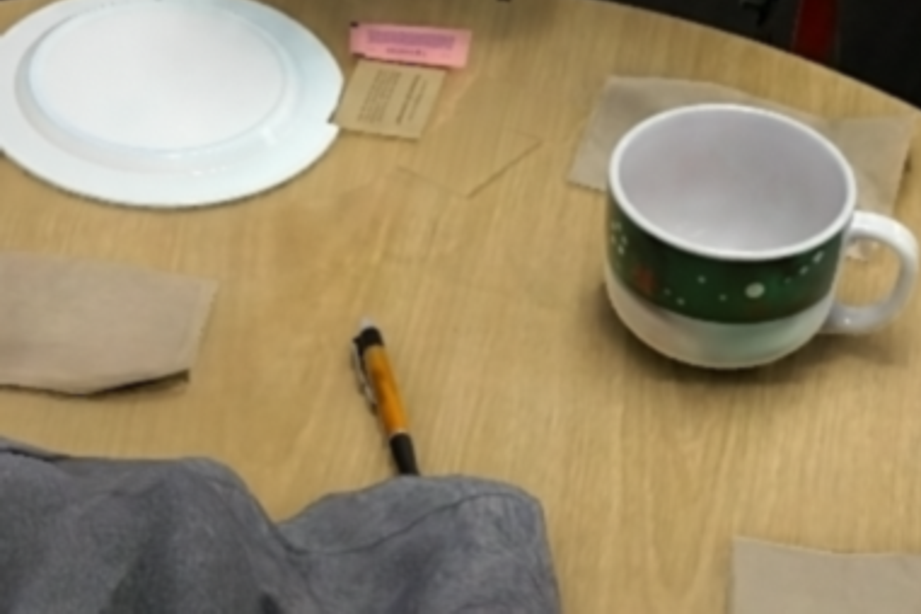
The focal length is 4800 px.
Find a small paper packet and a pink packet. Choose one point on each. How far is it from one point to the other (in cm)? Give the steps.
Small paper packet: at (368, 93), depth ≈ 247.0 cm
Pink packet: at (387, 47), depth ≈ 250.1 cm
Difference in the image plane ≈ 2.6 cm
Depth difference = 250.1 - 247.0 = 3.1 cm
Total distance = √(difference in the image plane² + depth difference²) = √(2.6² + 3.1²) = 4.0 cm
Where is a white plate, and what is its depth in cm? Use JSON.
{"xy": [250, 80], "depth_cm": 245.3}
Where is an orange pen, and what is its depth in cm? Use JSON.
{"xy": [407, 458], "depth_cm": 223.6}
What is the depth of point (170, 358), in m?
2.292
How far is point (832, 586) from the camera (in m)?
2.204
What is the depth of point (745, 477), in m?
2.262
